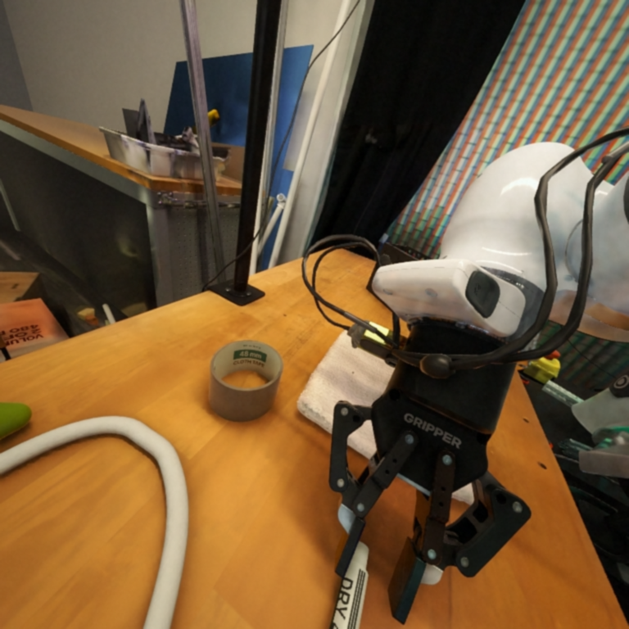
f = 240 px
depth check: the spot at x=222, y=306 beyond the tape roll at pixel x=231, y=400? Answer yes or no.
yes
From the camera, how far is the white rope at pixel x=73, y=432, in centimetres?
about 20.0 cm
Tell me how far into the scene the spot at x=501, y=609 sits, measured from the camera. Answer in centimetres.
about 18.3 cm
